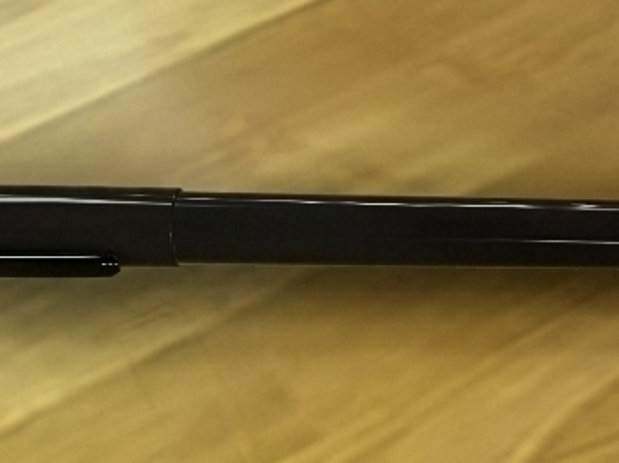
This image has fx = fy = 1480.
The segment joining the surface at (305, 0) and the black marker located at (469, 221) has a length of 7 cm.
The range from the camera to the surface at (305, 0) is 27 cm.
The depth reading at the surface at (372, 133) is 25 cm.
